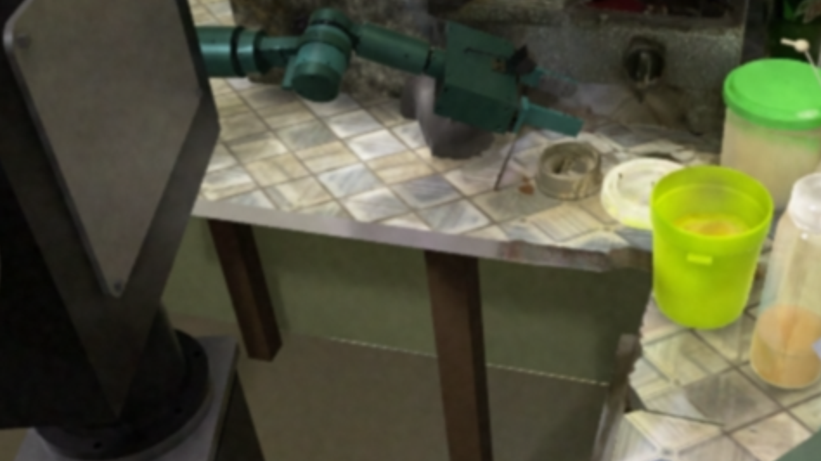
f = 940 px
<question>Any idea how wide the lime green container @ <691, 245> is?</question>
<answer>It's about 0.109 meters across.</answer>
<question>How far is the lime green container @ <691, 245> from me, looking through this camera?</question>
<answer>0.908 meters from the camera.</answer>
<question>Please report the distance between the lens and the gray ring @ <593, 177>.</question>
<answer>Approximately 1.169 meters.</answer>
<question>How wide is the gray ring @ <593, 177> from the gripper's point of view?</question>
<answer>It measures about 0.079 meters.</answer>
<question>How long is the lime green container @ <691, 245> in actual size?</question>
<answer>That's around 0.171 meters.</answer>
